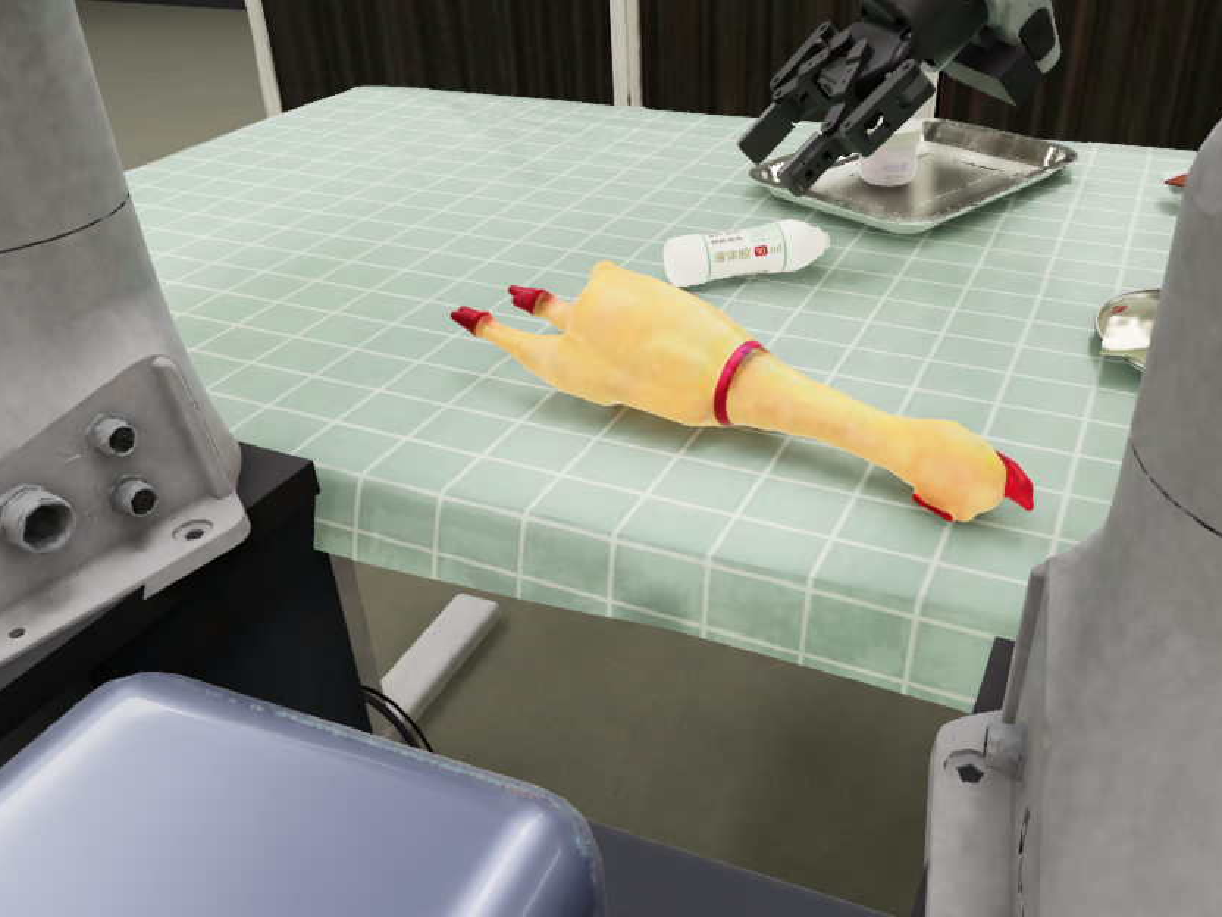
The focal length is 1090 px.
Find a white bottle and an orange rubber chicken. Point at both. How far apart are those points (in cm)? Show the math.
White bottle: pixel (708, 254), depth ~ 72.5 cm
Orange rubber chicken: pixel (646, 341), depth ~ 55.2 cm
Offset across the image ~ 8.2 cm
Depth offset = 72.5 - 55.2 = 17.3 cm
Straight-line distance = sqrt(offset across the image**2 + depth offset**2) = sqrt(8.2**2 + 17.3**2) = 19.1 cm
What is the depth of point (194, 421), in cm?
47.2
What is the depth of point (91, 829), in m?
0.33
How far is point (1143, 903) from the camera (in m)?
0.24
